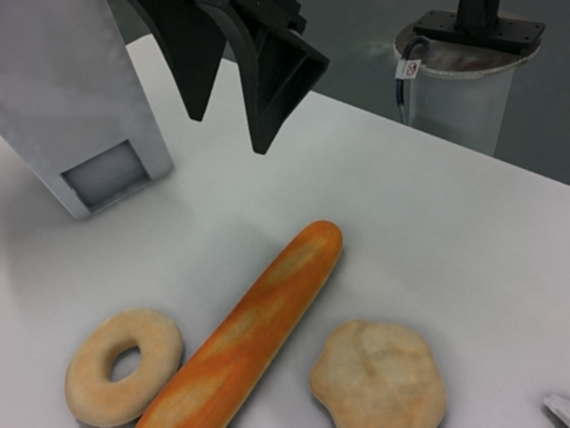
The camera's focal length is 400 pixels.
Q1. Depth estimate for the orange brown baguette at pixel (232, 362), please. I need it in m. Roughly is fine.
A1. ~0.33 m

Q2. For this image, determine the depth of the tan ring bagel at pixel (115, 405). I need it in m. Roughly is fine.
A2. ~0.34 m

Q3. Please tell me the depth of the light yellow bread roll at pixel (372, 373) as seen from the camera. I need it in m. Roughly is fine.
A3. ~0.30 m

